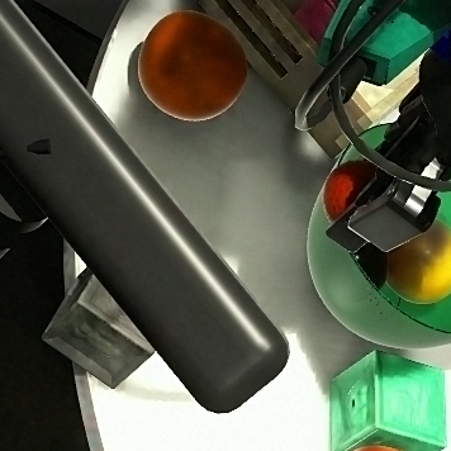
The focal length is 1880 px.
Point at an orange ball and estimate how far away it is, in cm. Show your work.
Pixel: (207, 75)
Edges: (152, 27), (230, 105)
Size in the image = sqrt((230 - 152)^2 + (105 - 27)^2) = 110 px
Real size: about 7.1 cm
Distance = focal length * real size / size in the image = 1880 * 7.1 / 110 = 121.3 cm
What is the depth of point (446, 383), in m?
1.27
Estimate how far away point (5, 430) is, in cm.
194.9
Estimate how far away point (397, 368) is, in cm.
118.4
